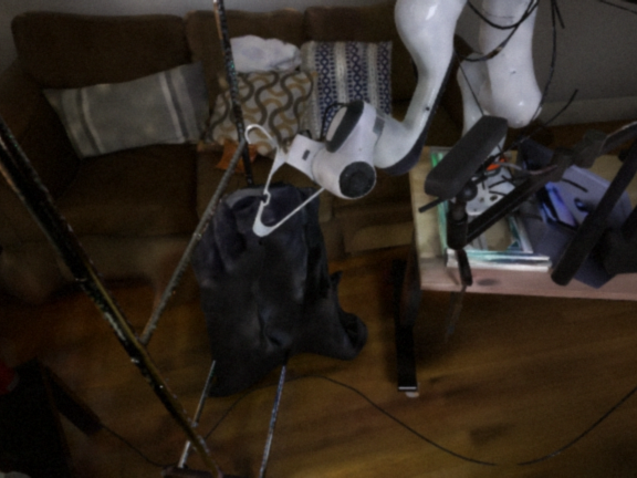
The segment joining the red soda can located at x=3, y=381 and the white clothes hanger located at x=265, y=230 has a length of 0.78 m.
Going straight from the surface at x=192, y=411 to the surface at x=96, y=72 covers 1.46 m.
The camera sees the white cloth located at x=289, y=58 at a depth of 1.90 m.
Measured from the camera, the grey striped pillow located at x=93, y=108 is 1.92 m away.
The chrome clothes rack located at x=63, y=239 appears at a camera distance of 0.60 m.
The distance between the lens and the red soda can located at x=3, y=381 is 1.20 m.
